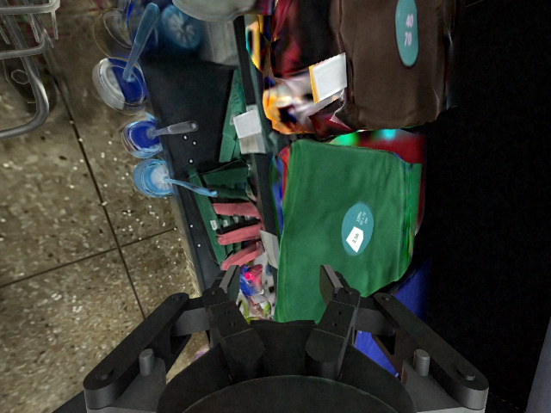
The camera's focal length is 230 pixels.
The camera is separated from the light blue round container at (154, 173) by 64.1 cm.
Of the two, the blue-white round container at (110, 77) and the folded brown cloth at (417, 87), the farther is the blue-white round container.
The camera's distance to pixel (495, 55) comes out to 41.8 cm.
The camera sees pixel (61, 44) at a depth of 55.9 cm.
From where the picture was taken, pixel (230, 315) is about 10.3 cm away.
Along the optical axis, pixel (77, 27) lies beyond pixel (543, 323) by 9.9 cm.
